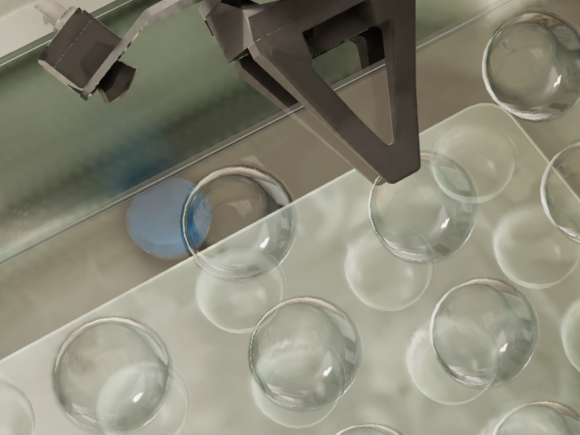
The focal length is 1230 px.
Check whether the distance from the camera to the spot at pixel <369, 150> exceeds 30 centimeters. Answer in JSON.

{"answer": true}

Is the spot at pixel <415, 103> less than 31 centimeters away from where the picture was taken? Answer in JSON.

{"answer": false}

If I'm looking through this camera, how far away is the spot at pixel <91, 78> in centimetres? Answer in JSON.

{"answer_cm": 46.6}

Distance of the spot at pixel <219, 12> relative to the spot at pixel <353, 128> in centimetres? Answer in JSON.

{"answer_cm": 7.5}

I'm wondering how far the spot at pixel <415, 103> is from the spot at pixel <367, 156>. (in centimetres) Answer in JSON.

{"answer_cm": 2.9}

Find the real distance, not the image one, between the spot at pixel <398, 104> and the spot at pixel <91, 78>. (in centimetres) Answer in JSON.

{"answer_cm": 12.0}

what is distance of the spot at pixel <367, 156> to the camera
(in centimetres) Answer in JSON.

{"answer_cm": 48.5}

